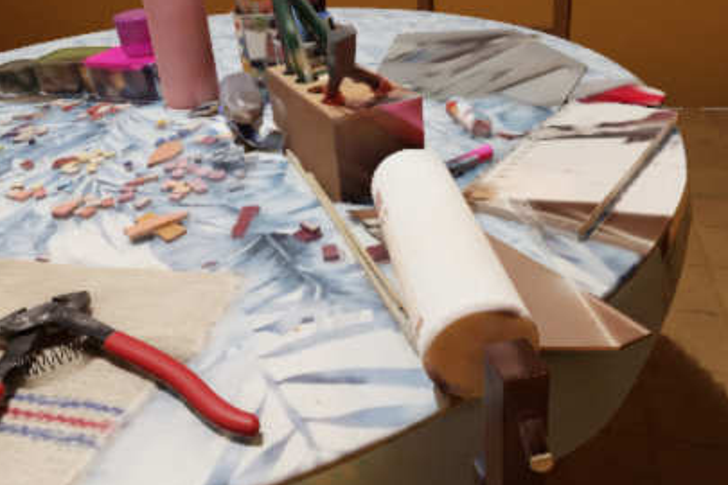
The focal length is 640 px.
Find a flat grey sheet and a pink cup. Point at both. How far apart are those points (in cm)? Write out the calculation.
Flat grey sheet: at (547, 78), depth ≈ 77.3 cm
Pink cup: at (178, 45), depth ≈ 77.3 cm
Offset in the image plane ≈ 44.8 cm
Depth offset = 77.3 - 77.3 = 0.0 cm
Distance = √(offset in the image plane² + depth offset²) = √(44.8² + 0.0²) = 44.8 cm
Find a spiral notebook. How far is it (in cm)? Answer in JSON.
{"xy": [563, 171], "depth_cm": 53.8}
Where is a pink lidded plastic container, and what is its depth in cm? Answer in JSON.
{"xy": [117, 78], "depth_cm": 86.0}
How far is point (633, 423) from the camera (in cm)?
125.7
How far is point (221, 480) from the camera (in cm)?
31.0
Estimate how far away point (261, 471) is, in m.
0.31
